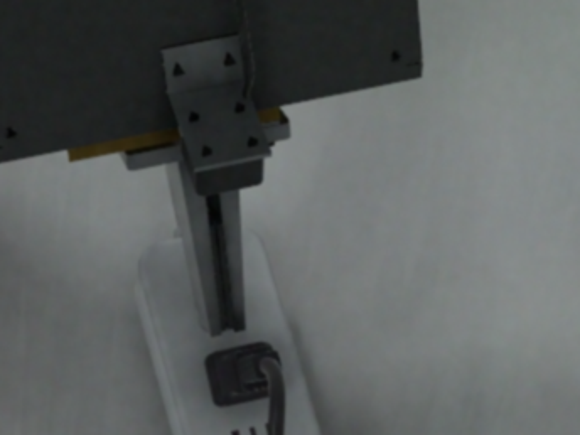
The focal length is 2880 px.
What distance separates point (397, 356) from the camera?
1101 millimetres

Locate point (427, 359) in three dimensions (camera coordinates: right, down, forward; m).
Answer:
(0.053, 0.054, 1.102)

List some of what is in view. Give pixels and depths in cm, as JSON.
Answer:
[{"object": "black power plug", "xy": [228, 388], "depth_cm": 103.7}, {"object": "black power cord", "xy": [275, 371], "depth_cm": 99.9}]

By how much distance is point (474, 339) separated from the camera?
1107 mm

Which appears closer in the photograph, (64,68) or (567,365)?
(64,68)

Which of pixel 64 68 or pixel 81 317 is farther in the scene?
pixel 81 317

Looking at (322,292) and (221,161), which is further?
(322,292)

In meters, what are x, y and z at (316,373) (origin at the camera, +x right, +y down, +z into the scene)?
(0.010, 0.059, 1.094)

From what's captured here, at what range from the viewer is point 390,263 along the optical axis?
3.663 ft

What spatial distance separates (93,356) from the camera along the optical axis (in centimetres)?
108.7

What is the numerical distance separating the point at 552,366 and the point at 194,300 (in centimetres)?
14.7

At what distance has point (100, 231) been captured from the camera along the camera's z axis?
43.65 inches

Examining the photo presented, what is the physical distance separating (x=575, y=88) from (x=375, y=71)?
17.9cm

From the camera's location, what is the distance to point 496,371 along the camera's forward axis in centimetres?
110.3

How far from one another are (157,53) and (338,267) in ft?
0.558

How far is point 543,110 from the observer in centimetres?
115.1

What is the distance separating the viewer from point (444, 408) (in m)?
1.094

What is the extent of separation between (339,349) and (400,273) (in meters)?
0.040
